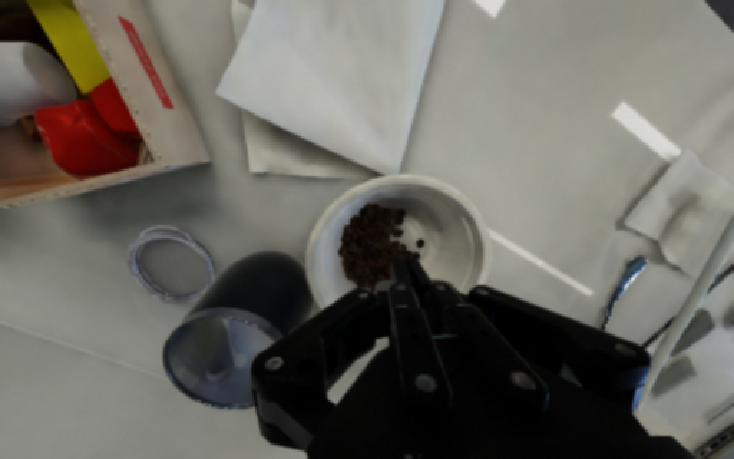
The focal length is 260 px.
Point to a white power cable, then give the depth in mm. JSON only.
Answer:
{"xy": [670, 336], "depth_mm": 237}

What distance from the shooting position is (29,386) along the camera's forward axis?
0.812ft

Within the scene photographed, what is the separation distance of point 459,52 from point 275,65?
0.146 metres

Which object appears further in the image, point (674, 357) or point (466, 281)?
point (674, 357)

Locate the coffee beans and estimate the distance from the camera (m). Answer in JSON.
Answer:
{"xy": [382, 245], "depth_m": 0.250}

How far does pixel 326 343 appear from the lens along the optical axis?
0.300ft

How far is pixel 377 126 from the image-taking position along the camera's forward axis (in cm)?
20.8

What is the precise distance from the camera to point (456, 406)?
0.066 meters

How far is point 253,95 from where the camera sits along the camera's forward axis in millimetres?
177

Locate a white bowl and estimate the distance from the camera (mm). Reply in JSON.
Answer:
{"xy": [442, 228], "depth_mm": 252}

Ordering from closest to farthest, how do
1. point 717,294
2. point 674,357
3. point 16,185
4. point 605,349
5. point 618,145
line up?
point 605,349 → point 16,185 → point 618,145 → point 717,294 → point 674,357

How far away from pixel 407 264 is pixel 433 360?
89 mm

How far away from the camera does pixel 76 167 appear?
7.01 inches

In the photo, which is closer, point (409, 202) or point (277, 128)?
point (277, 128)

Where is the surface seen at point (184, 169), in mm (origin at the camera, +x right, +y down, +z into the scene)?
(-165, -54, 231)

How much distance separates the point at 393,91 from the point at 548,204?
0.191 meters

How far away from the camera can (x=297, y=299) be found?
19.8cm

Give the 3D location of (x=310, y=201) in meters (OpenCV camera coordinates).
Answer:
(-0.054, -0.027, 0.246)

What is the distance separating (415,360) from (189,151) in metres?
0.222

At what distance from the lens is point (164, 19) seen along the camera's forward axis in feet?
0.638
